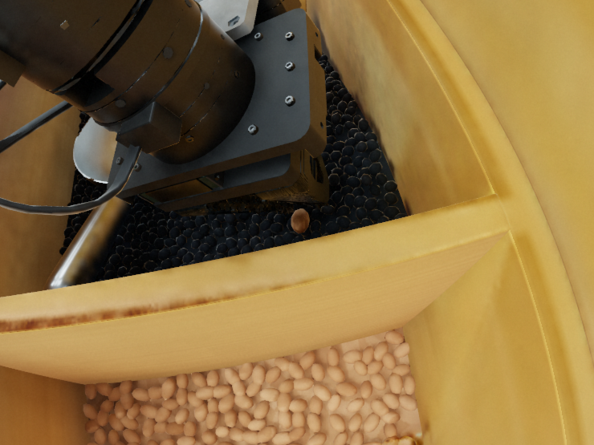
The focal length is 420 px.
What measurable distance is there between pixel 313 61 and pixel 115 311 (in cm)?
11.2

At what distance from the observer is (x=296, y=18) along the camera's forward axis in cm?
15.3

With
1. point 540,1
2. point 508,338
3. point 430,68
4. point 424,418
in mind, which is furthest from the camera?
point 424,418

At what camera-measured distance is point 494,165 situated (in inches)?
5.85

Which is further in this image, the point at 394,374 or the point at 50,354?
the point at 394,374

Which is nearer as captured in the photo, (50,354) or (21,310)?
(21,310)

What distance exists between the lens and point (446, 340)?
21.0 cm

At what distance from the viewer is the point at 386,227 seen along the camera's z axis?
13.8 centimetres

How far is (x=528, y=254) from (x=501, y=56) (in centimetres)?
7.3

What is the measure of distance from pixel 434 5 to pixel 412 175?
0.09m

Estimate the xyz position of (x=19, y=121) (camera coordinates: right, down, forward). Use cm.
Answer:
(-18.5, -6.8, 23.2)

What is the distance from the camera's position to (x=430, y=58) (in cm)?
17.2

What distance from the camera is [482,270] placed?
0.16m

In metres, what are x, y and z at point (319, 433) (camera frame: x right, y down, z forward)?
(0.020, 0.142, 0.261)

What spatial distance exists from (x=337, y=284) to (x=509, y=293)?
0.07 meters

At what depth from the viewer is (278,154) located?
0.458 ft

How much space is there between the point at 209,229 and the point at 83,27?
203 millimetres

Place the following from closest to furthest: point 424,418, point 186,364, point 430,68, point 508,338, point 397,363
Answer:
point 508,338 < point 430,68 < point 186,364 < point 424,418 < point 397,363

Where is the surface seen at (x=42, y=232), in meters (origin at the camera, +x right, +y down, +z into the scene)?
(-0.172, 0.008, 0.247)

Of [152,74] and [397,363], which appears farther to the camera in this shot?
[397,363]

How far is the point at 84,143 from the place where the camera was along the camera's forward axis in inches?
11.49

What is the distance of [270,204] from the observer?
228 mm

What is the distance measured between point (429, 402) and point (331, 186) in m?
0.15
